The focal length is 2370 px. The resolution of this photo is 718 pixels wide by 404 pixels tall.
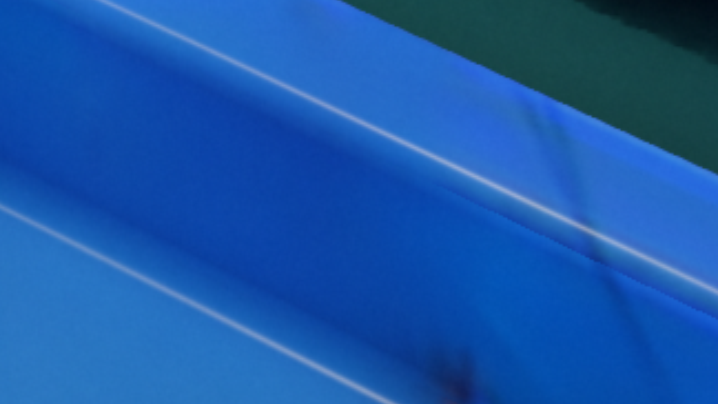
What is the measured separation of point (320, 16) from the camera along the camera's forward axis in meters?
0.230

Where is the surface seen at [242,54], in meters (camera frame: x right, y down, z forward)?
(-0.011, -0.014, 0.228)

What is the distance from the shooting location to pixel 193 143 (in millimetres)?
235

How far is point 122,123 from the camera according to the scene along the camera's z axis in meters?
0.239

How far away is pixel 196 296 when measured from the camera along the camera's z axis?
9.68 inches

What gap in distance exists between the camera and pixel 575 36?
0.266 meters

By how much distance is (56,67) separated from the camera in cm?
24.0

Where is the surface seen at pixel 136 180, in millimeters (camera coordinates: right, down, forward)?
(-23, -2, 243)

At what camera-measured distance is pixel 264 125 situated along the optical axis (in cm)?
22.8

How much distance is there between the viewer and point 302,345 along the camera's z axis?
24.2 cm

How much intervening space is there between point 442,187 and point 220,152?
0.026m

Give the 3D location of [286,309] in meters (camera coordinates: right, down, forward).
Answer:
(-0.007, 0.011, 0.242)

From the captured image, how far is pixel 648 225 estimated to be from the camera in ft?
0.706
